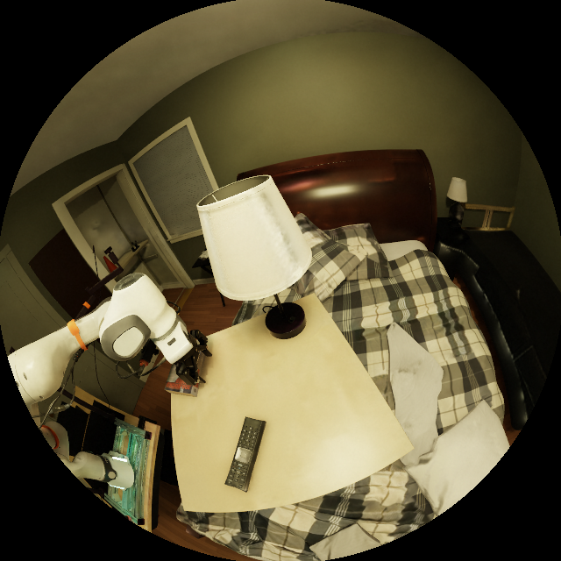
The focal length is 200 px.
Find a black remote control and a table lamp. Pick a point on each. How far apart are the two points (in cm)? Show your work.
Black remote control: pixel (242, 451), depth ≈ 29.9 cm
Table lamp: pixel (253, 238), depth ≈ 29.7 cm
Difference in the image plane ≈ 43.3 cm
Depth difference = 29.9 − 29.7 = 0.2 cm
Total distance = √(difference in the image plane² + depth difference²) = √(43.3² + 0.2²) = 43.3 cm
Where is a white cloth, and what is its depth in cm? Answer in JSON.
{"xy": [417, 391], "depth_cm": 59.2}
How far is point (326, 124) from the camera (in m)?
1.192
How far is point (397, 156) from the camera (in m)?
1.134
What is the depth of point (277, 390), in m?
0.428
